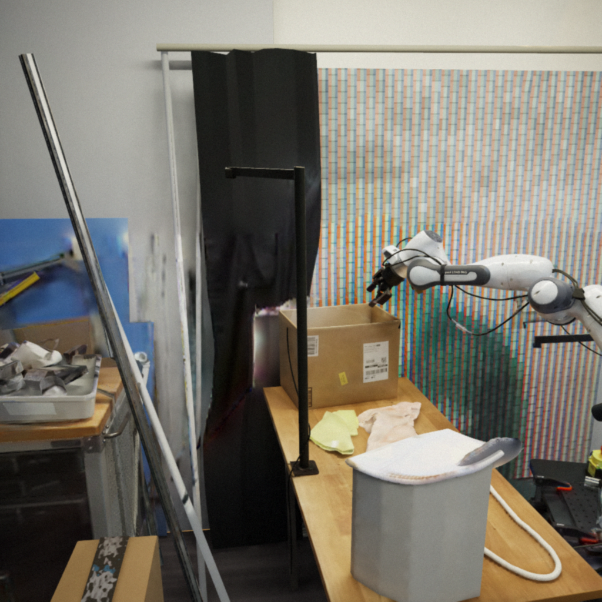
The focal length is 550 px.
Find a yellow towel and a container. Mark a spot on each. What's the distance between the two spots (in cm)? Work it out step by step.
Yellow towel: at (330, 439), depth ~ 176.7 cm
Container: at (427, 515), depth ~ 108.2 cm
Gap across the image ~ 15.4 cm
Depth gap = 176.7 - 108.2 = 68.5 cm
Total distance = sqrt(gap across the image**2 + depth gap**2) = sqrt(15.4**2 + 68.5**2) = 70.2 cm
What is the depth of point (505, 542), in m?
1.318
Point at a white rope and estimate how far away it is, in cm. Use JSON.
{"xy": [541, 541], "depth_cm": 130.3}
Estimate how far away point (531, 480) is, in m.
2.802
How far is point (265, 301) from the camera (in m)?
2.319
